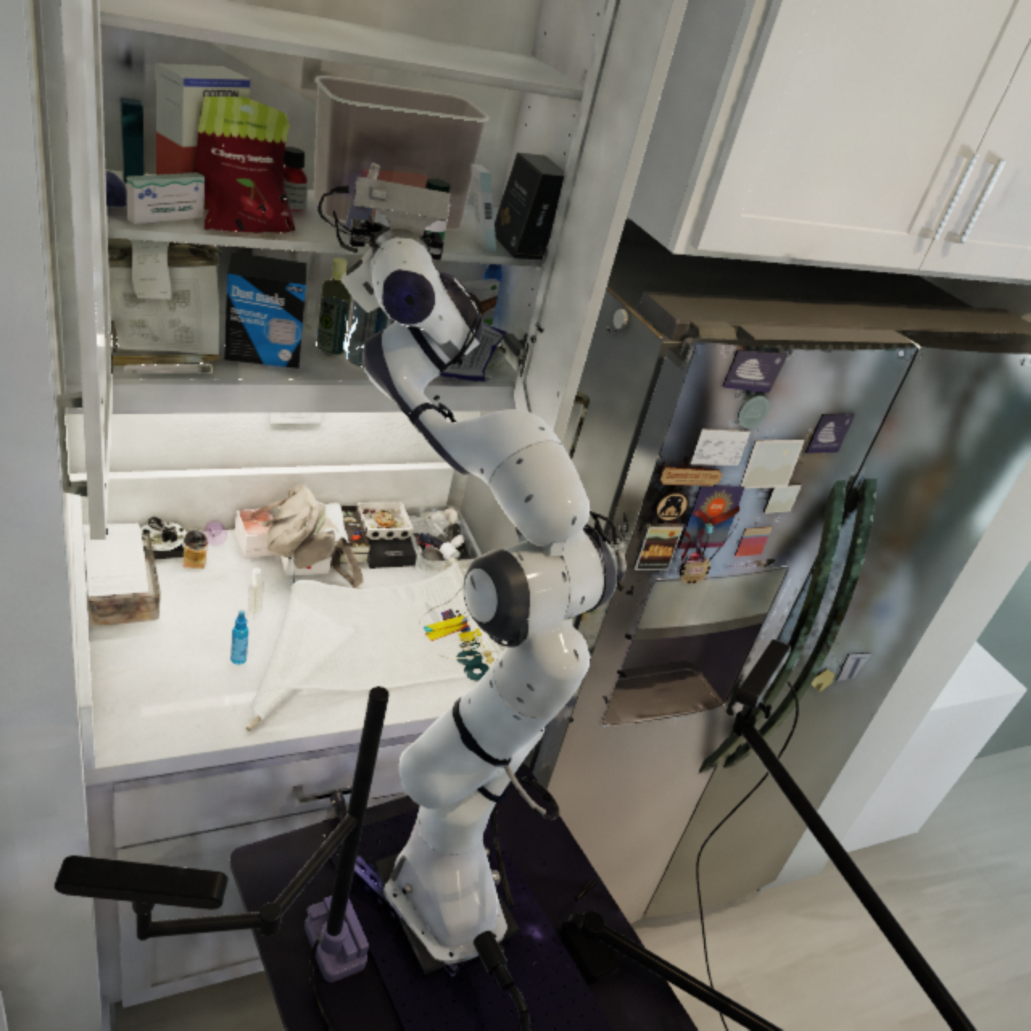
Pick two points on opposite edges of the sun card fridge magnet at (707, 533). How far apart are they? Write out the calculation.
True size ≈ 13.7 cm
Endpoints: (698, 561), (723, 485)
Apparent size = √((723 − 698)² + (561 − 485)²) = 80 px
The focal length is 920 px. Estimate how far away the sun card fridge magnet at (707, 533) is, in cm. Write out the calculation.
Distance from the camera = focal length × true size / apparent size = 920 × 13.7 / 80 = 157.6 cm
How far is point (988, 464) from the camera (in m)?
1.780
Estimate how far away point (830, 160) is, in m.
1.369
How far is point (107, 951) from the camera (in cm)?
187.8
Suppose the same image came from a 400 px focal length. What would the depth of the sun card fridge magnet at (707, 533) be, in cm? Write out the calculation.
Distance from the camera = focal length × true size / apparent size = 400 × 13.7 / 80 = 68.5 cm
